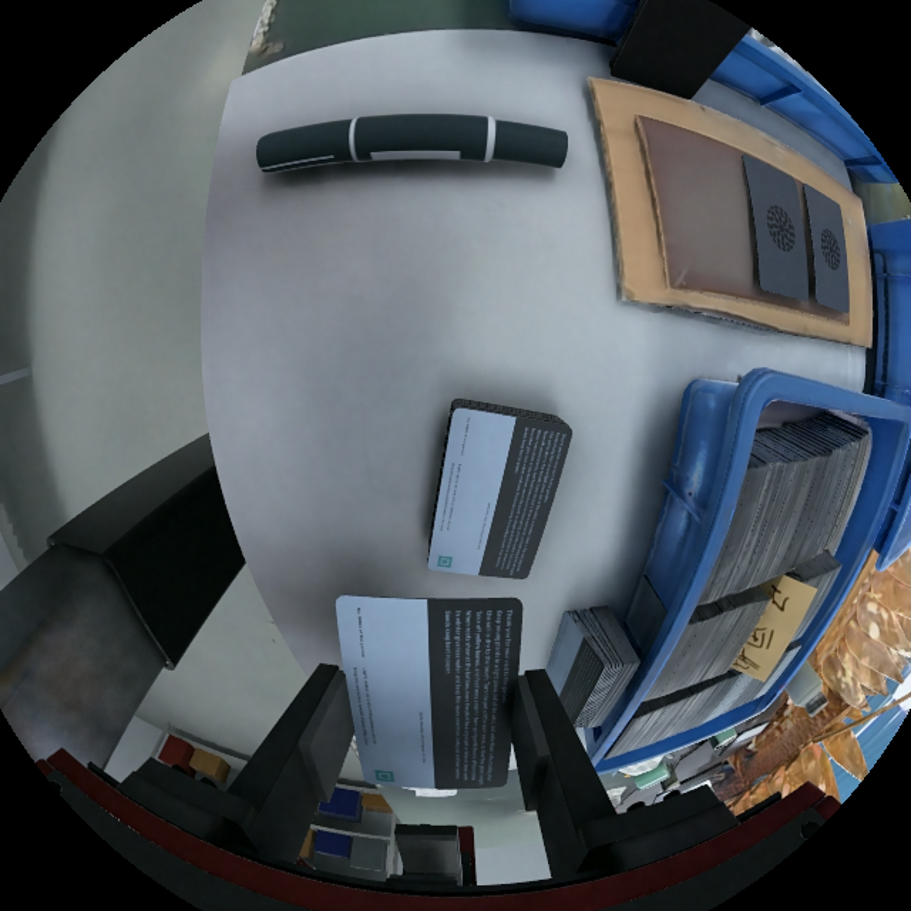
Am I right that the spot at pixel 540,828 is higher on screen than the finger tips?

No.

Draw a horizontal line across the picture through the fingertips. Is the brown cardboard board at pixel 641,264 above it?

Yes.

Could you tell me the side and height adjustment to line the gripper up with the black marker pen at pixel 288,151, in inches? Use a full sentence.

Aligning the claw with the black marker pen at pixel 288,151 in the gripper's own frame takes 2.6 inches to the left and 8.5 inches up.

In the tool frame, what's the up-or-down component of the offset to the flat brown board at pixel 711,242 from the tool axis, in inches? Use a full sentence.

In the end effector frame, the vertical misalignment between the approach axis and the flat brown board at pixel 711,242 is 7.6 inches up.

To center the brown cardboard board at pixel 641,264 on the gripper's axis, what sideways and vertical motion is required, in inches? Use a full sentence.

Aligning the claw with the brown cardboard board at pixel 641,264 in the gripper's own frame takes 3.9 inches to the right and 6.9 inches up.

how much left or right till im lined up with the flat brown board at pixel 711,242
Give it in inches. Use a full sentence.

The left-right offset of the flat brown board at pixel 711,242 with respect to the end effector is 5.6 inches to the right.

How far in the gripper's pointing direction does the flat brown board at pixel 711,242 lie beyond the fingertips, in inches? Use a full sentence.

Along the tool axis, the flat brown board at pixel 711,242 sits beyond the tool tip by 1.4 inches.

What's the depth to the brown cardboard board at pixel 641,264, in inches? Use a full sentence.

The depth of the brown cardboard board at pixel 641,264 is 5.6 inches.

